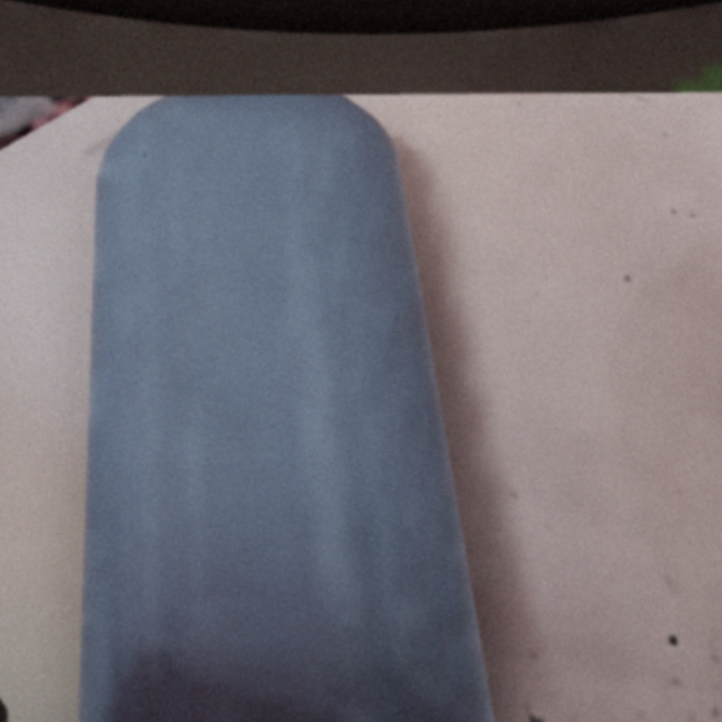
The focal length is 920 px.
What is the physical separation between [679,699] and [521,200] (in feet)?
0.358

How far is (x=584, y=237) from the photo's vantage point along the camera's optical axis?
8.05 inches

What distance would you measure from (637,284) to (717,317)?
1.8 cm

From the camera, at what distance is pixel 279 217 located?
0.528ft

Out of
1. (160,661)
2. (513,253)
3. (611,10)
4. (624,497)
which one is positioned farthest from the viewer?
(513,253)

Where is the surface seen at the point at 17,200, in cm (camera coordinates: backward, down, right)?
(-20.7, -3.6, -7.6)

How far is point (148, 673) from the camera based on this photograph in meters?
0.125

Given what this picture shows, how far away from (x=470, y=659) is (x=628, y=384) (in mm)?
78

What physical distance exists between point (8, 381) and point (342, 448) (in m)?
0.082

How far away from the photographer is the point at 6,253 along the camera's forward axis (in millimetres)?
200

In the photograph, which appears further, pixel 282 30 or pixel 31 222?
pixel 31 222

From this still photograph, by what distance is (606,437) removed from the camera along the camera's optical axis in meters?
0.181

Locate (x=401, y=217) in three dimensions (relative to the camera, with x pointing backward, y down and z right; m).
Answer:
(-0.170, -0.026, 0.007)

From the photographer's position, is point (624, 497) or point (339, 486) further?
point (624, 497)

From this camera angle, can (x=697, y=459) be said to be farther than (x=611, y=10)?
Yes

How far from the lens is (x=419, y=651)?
12.7cm

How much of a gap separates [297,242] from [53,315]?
6.4 centimetres

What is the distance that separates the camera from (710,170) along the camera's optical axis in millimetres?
214

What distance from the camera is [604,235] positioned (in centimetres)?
20.5

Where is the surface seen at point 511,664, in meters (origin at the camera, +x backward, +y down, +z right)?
(-0.160, 0.053, 0.026)

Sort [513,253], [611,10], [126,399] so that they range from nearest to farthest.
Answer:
[611,10], [126,399], [513,253]

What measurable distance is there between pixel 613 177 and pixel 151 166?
107 mm

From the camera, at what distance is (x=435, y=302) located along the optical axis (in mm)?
196
